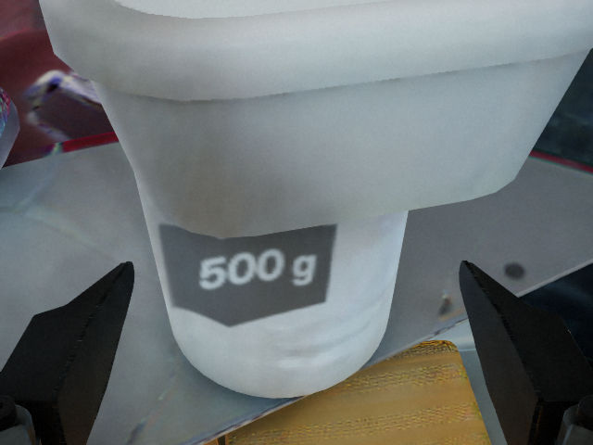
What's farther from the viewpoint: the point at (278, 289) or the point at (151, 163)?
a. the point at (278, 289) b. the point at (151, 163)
a
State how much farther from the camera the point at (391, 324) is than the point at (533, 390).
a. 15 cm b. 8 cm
a
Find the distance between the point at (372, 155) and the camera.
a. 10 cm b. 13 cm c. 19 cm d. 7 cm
b
